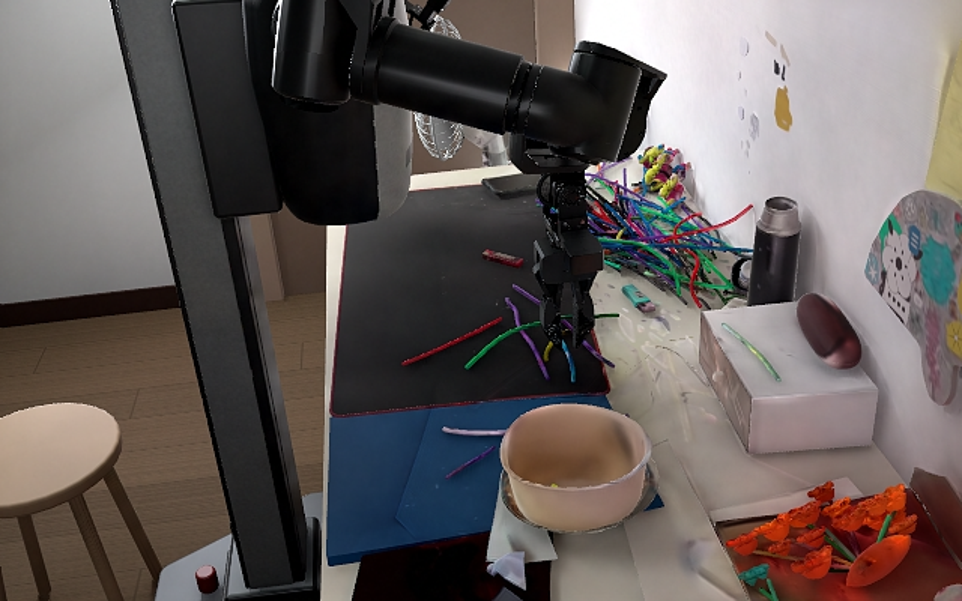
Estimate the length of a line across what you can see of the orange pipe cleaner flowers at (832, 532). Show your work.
Physical size ≈ 15.9 cm
Opposite edges: (754, 529), (910, 536)
Size in the image = √((910 - 754)² + (536 - 529)²) = 156 px
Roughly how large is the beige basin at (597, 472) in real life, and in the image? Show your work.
Physical size ≈ 15.7 cm
Opposite edges: (503, 468), (645, 468)
Size in the image = 645 - 503 = 142 px
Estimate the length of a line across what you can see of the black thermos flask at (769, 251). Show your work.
Physical size ≈ 6.2 cm
Opposite edges: (753, 250), (797, 254)
Size in the image = √((797 - 753)² + (254 - 250)²) = 44 px
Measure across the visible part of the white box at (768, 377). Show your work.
Physical size ≈ 21.4 cm
Opposite edges: (709, 382), (864, 371)
Size in the image = √((864 - 709)² + (382 - 371)²) = 155 px
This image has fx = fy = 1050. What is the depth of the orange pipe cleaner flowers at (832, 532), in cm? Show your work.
Distance from the camera = focal length × physical size / size in the image = 1050 × 15.9 / 156 = 107.0 cm
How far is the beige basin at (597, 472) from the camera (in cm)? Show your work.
Distance from the camera = focal length × physical size / size in the image = 1050 × 15.7 / 142 = 116.1 cm
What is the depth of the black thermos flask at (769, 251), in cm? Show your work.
Distance from the camera = focal length × physical size / size in the image = 1050 × 6.2 / 44 = 148.0 cm
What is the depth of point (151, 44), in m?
1.25
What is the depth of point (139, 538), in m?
2.21
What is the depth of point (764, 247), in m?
1.50
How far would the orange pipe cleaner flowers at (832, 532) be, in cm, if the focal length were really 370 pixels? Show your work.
Distance from the camera = focal length × physical size / size in the image = 370 × 15.9 / 156 = 37.7 cm
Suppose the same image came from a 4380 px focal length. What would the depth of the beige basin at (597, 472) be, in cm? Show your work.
Distance from the camera = focal length × physical size / size in the image = 4380 × 15.7 / 142 = 484.3 cm
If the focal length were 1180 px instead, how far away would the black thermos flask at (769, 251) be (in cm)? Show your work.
Distance from the camera = focal length × physical size / size in the image = 1180 × 6.2 / 44 = 166.3 cm
